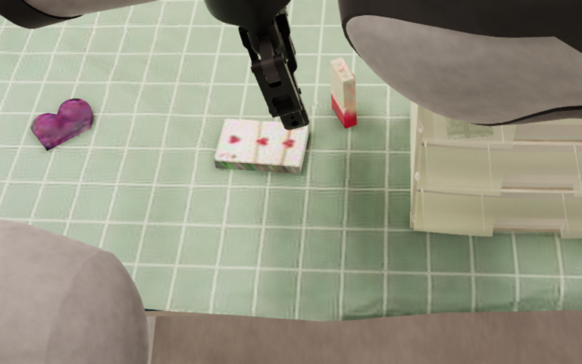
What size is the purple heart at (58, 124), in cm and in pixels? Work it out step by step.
Physical size ~ 6.5 cm
Edges: (36, 136), (90, 108)
Size in pixels = sqrt((90 - 36)**2 + (136 - 108)**2) = 61 px
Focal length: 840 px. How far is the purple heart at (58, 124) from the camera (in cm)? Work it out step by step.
Depth = focal length * physical size / size in pixels = 840 * 6.5 / 61 = 89.5 cm
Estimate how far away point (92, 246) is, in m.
0.36
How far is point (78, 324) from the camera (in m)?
0.32
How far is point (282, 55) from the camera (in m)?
0.62
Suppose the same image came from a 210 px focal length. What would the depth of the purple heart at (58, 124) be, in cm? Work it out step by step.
Depth = focal length * physical size / size in pixels = 210 * 6.5 / 61 = 22.4 cm
